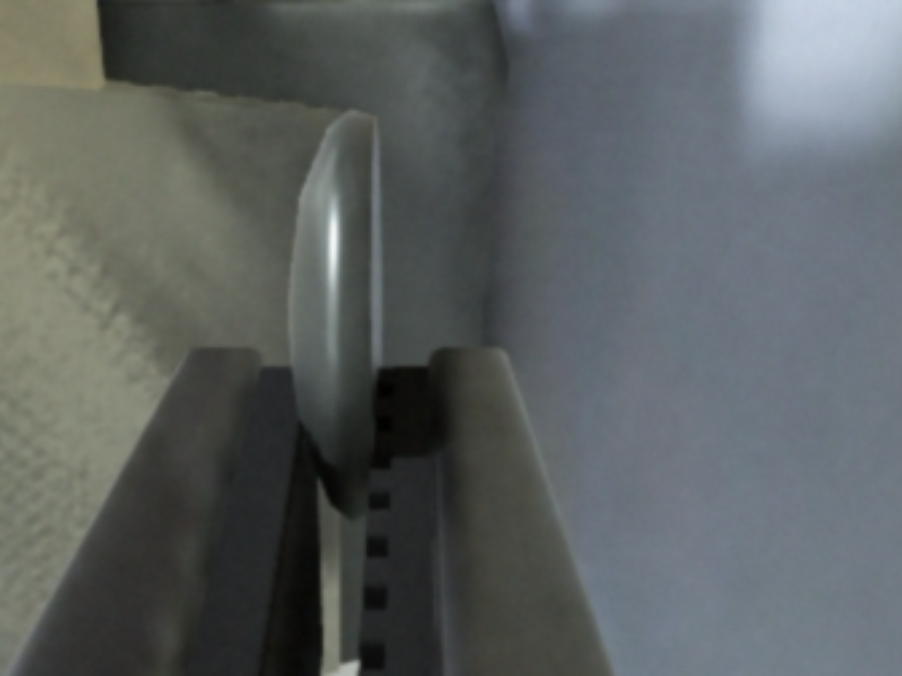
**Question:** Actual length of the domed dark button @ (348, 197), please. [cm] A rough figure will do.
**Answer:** In the real world, the longest dimension of the domed dark button @ (348, 197) is about 2 cm.

